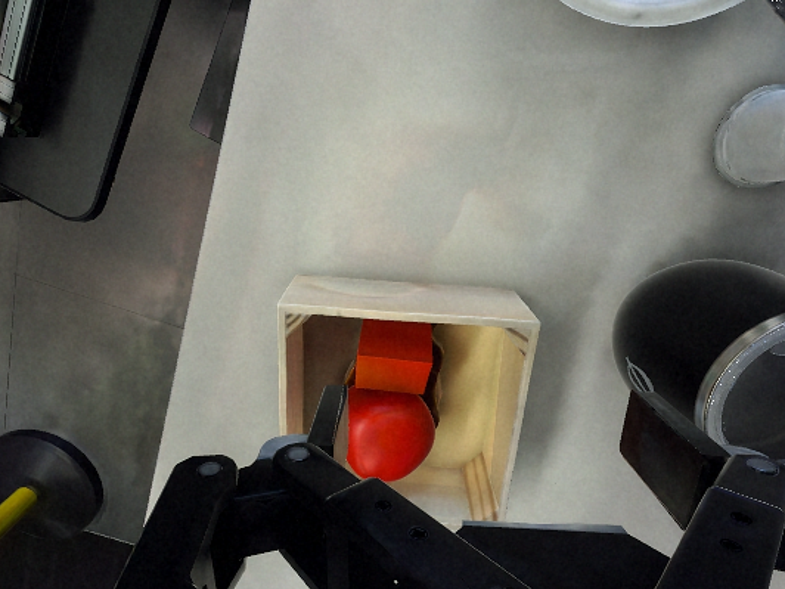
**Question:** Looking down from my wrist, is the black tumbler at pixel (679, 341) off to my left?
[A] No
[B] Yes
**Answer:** [A]

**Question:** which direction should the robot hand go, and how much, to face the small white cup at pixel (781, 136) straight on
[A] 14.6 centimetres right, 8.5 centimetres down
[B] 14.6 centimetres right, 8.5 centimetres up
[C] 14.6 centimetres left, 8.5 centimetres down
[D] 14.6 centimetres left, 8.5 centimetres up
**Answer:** [B]

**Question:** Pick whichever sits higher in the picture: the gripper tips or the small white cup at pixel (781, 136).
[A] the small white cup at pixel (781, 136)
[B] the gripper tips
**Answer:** [A]

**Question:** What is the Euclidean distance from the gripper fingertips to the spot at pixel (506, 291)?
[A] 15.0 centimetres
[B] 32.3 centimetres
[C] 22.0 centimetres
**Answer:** [A]

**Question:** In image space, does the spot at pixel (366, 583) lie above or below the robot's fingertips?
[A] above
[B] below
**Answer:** [B]

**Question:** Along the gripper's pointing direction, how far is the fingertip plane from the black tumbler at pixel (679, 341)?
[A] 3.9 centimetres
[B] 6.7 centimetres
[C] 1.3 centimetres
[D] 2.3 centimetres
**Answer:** [B]

